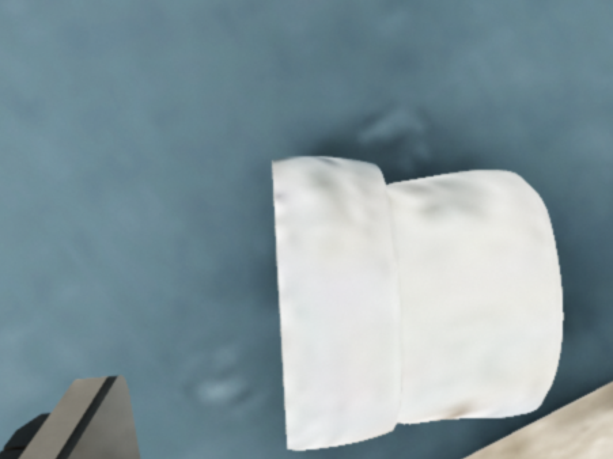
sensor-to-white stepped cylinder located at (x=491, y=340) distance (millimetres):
166
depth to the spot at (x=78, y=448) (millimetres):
128
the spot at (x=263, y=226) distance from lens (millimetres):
215
